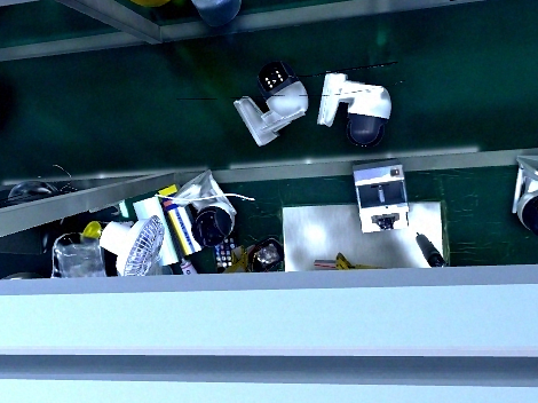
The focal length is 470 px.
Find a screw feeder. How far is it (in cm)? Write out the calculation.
Position in the image: (379, 206)
Endpoints: (377, 162), (386, 230)
Apparent span = √((386 - 377)² + (230 - 162)²) = 69 px
True span ≈ 19.0 cm
Depth = focal length · true span / apparent span = 470 · 19.0 / 69 = 129.4 cm
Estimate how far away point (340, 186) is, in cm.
138.6
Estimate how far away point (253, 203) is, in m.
1.44
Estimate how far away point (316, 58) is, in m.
1.36
